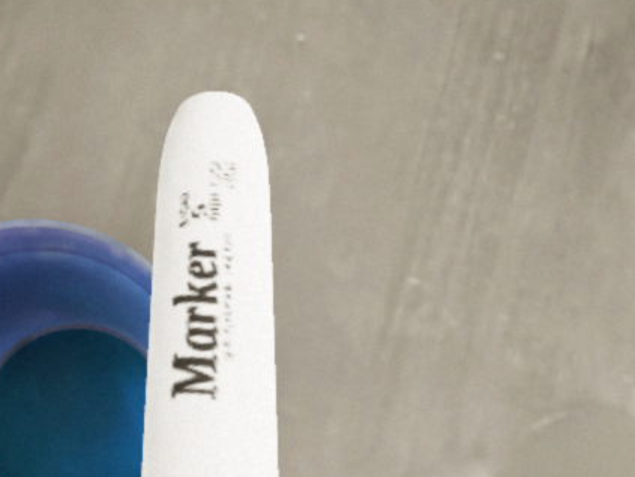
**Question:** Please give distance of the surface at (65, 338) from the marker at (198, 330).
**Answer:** around 5.2 in

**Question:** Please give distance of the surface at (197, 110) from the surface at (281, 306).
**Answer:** around 4.4 in

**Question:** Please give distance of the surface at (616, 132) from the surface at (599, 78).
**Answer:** around 0.6 in

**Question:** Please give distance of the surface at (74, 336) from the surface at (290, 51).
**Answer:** around 3.9 in

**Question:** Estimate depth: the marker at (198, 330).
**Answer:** around 7.5 in

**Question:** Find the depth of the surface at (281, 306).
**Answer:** around 12.7 in

